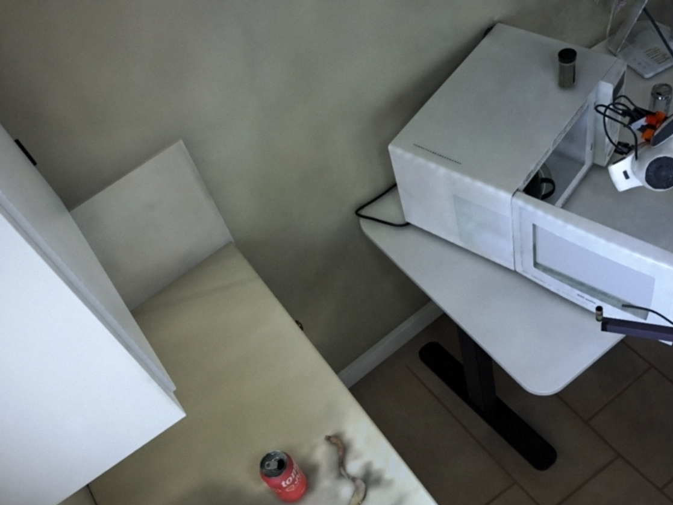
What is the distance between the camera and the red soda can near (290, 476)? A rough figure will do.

1.4 m

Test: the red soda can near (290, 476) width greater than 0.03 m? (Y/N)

Y

